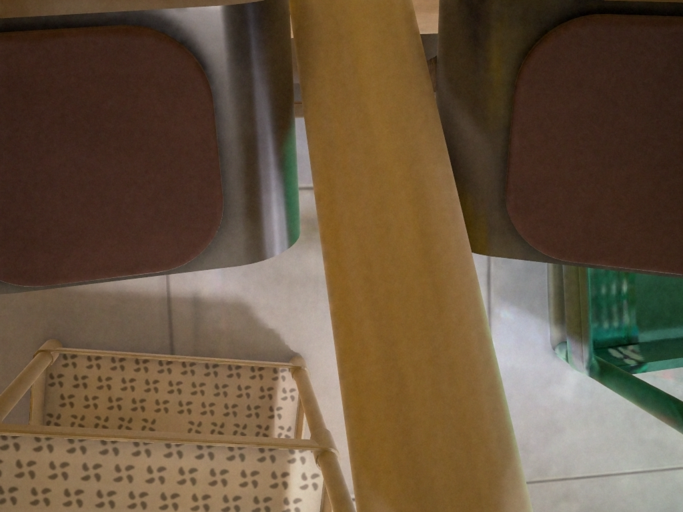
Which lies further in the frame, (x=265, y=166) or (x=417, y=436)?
(x=265, y=166)

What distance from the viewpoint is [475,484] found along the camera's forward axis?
0.225 ft

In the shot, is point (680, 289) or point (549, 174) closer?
point (549, 174)

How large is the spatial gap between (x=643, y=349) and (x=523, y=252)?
3.177 ft

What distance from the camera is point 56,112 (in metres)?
0.084

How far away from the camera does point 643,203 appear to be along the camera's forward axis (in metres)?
0.090

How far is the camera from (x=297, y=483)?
2.323 ft

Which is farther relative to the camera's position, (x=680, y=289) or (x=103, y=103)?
(x=680, y=289)

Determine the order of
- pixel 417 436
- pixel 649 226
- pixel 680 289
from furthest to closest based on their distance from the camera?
1. pixel 680 289
2. pixel 649 226
3. pixel 417 436

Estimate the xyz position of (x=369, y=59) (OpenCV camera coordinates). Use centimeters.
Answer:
(0.3, -2.3, 9.1)

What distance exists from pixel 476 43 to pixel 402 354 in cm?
3.9

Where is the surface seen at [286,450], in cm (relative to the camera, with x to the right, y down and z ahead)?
(-5.1, 17.9, 70.2)

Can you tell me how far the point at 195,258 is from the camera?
3.87 inches

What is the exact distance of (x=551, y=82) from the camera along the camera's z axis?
87mm

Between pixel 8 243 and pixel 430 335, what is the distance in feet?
0.166

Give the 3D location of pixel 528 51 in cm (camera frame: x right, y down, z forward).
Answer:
(2.2, -2.4, 8.8)

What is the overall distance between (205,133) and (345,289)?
0.025m

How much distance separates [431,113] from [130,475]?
66.1 cm

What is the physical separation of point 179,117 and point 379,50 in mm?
25

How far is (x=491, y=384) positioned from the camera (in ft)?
0.247

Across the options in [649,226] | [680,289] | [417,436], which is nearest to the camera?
[417,436]

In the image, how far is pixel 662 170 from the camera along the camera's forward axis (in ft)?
0.287

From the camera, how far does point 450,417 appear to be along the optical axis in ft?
0.234
